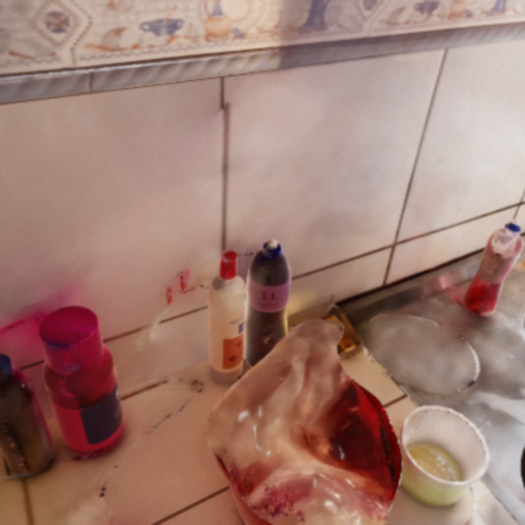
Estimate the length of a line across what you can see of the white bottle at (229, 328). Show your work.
True span ≈ 5.6 cm
Edges: (208, 328), (245, 328)
Apparent span = 245 - 208 = 37 px
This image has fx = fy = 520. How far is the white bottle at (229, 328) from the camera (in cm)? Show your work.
Distance = focal length × true span / apparent span = 520 × 5.6 / 37 = 78.7 cm
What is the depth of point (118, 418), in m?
0.745
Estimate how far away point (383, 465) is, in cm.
67.7
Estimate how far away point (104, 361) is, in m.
0.675
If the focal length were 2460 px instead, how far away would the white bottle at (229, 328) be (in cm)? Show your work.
Distance = focal length × true span / apparent span = 2460 × 5.6 / 37 = 372.3 cm
